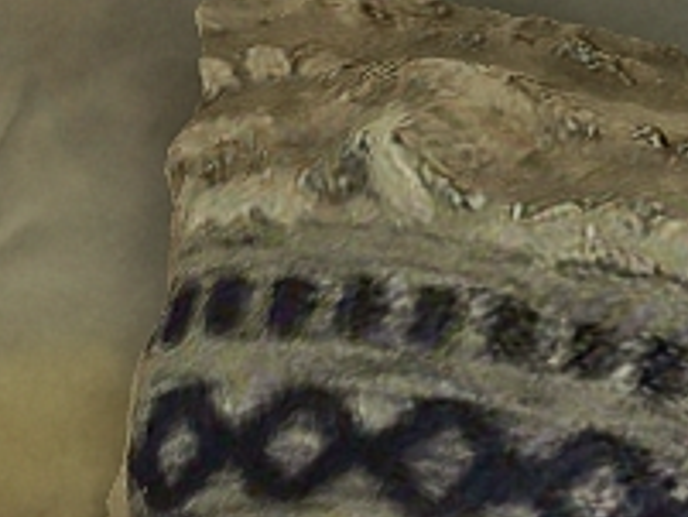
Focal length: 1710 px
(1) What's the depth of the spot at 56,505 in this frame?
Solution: Approximately 21.6 inches.
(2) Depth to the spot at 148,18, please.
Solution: Approximately 23.9 inches.
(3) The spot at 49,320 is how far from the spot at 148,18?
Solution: Approximately 4.5 inches.
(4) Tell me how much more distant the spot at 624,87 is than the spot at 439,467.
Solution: Approximately 3.1 inches.
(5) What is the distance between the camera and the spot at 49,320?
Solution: Approximately 22.3 inches.
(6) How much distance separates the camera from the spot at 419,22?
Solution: Approximately 21.3 inches.
